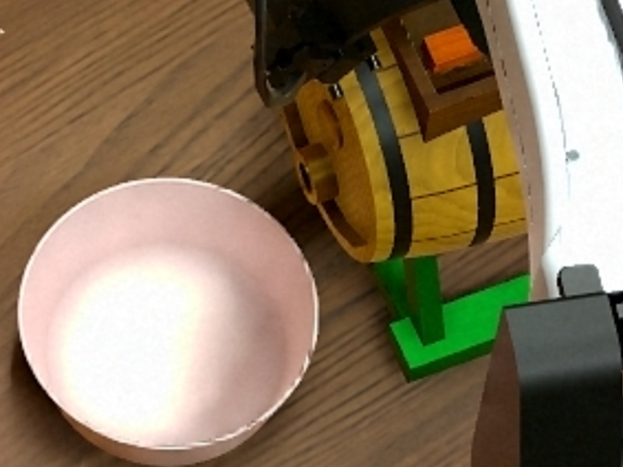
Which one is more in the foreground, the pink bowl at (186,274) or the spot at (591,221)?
The nearer one is the spot at (591,221).
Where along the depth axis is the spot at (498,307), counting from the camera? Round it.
Estimated at 1.5 meters.
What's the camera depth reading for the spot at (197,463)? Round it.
It's about 1.5 meters away.
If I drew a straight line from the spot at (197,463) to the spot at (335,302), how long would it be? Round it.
It's about 0.1 meters.
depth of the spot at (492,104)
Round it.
1.4 meters, roughly.
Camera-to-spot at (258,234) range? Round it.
I'd estimate 1.5 meters.
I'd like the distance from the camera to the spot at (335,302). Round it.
Close to 1.5 meters.
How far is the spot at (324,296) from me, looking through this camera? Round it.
It's 1.5 meters away.
